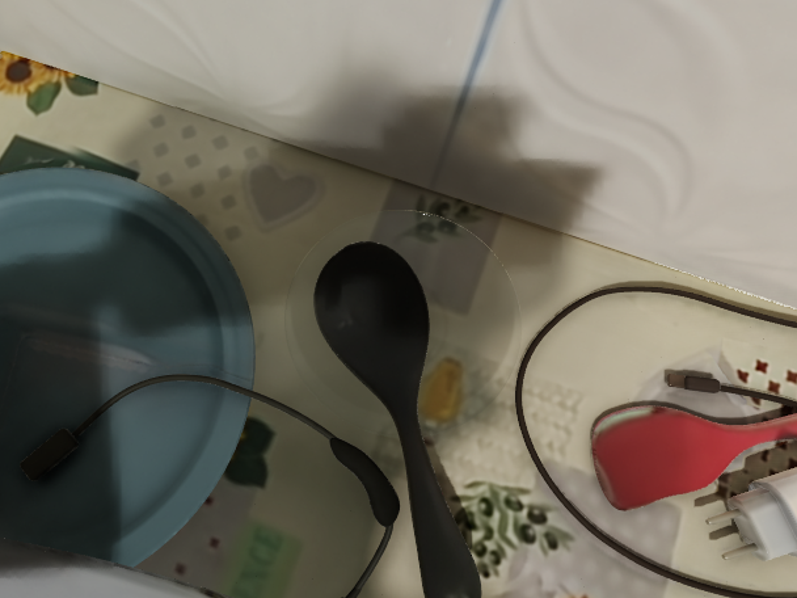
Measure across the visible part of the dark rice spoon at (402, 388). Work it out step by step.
Physical size ≈ 20.9 cm
Opposite edges: (346, 245), (482, 593)
Size in the image = √((482 - 346)² + (593 - 245)²) = 374 px
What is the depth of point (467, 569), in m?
0.265
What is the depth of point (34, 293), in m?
0.329
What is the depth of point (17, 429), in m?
0.308
